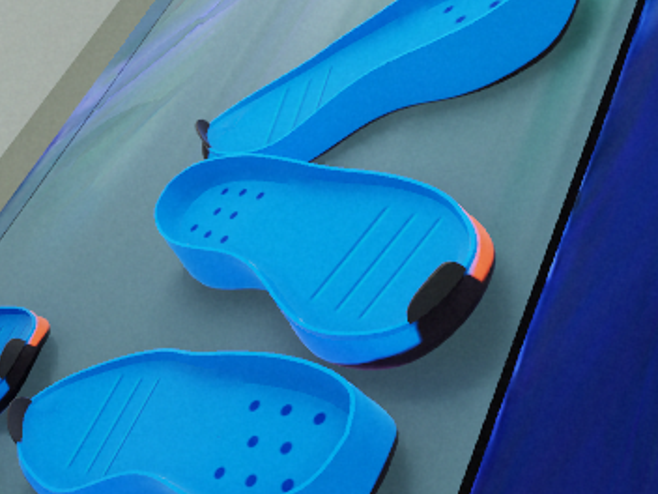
How far is the blue shoe sole seen at <415, 261> from me, looking through this camera? Tell me briefly.
=> Its depth is about 350 millimeters.
Checking: how far is pixel <88, 438> from my camera right now? Tell me briefly.
=> Somewhere near 393 millimeters.
i need the depth for pixel <243, 186>
Tell me briefly.
=> 463 millimeters.
Let me check the distance from the blue shoe sole seen at <415, 261> to pixel <402, 100>. Tell me briefly.
=> roughly 140 millimeters
camera to pixel <522, 128> distance pls
Tell me briefly.
=> Maybe 400 millimeters.
Work out how far pixel <27, 232> is from the camera's viewpoint. Tell me briefly.
=> 698 millimeters, roughly.
Could you estimate how far pixel <70, 442> is from the camera? Tell me briefly.
=> 397 millimeters, roughly.
